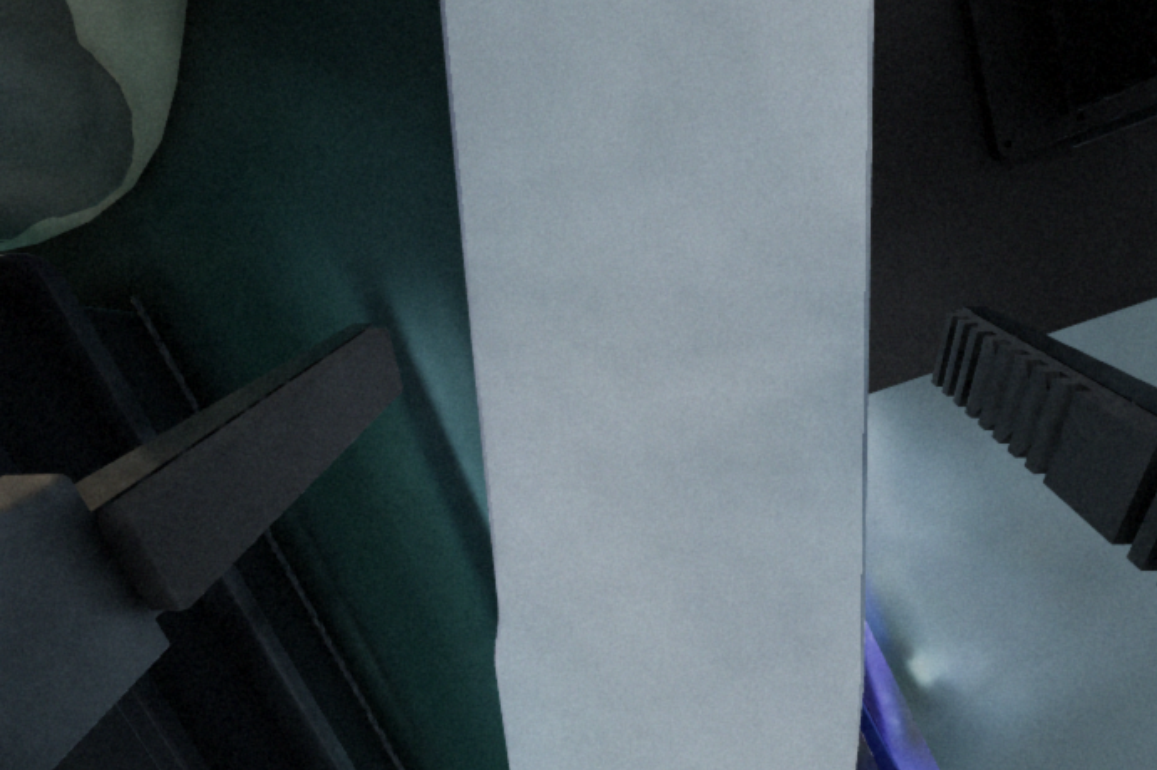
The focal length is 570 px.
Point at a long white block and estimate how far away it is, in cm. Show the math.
Pixel: (618, 342)
Opposite edges: (472, 342), (869, 342)
Size in pixels = 869 − 472 = 397 px
Real size ≈ 6.8 cm
Distance = focal length × real size / size in pixels = 570 × 6.8 / 397 = 9.8 cm
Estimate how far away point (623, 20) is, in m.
0.086
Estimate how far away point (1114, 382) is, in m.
0.065
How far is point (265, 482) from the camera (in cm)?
6.6
